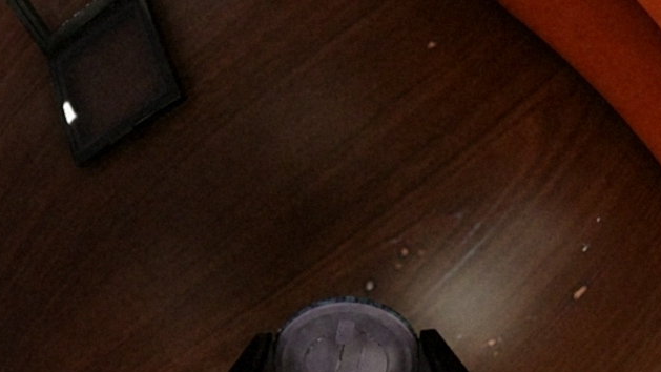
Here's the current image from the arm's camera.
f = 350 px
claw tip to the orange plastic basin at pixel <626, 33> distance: 15.1 centimeters
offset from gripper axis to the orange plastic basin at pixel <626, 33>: 10.9 centimeters right, then 9.3 centimeters up
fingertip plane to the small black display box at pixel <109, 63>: 8.6 centimeters
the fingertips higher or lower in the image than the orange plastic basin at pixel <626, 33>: lower
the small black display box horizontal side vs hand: left
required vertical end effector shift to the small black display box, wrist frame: 7.4 centimeters up
